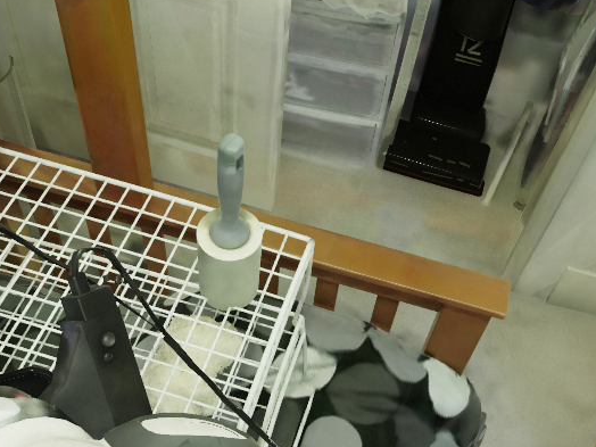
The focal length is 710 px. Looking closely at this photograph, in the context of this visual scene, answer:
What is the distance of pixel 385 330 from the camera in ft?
3.877

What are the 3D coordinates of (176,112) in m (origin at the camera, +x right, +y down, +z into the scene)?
(-0.350, -0.325, 2.111)

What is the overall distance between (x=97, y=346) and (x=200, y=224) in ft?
0.677

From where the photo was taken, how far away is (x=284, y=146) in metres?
2.544

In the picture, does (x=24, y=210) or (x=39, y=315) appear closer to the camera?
(x=39, y=315)

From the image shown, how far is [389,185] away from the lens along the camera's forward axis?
2458 mm

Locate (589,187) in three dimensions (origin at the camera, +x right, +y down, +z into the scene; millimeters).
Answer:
(767, -96, 1812)

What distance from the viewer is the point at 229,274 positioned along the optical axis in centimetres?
68.8

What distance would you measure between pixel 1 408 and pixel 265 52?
150.8cm

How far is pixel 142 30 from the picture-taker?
192.9 cm

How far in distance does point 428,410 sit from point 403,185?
1.424 meters

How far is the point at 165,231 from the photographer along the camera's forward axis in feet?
3.753

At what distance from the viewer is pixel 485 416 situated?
1273 millimetres

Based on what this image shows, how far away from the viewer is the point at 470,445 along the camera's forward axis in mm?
1253

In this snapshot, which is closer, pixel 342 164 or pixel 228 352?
pixel 228 352

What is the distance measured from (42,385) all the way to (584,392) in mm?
1736

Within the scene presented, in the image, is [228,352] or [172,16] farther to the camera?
[172,16]
